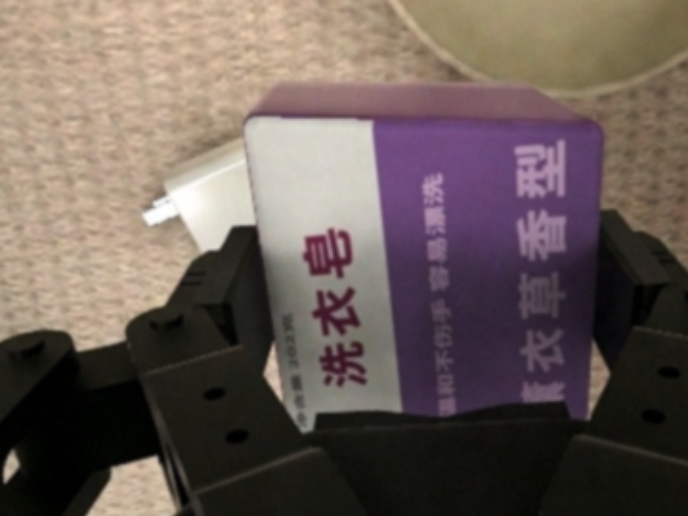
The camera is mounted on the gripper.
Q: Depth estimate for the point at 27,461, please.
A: 10.9 cm
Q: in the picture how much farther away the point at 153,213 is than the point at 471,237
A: 14.3 cm
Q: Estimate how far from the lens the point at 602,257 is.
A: 12.9 cm
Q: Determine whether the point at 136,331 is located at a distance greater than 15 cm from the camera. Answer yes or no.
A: no
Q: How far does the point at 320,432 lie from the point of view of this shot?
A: 8.5 cm
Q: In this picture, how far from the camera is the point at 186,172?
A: 26.4 cm
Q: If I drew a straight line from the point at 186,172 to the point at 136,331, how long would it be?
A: 16.1 cm
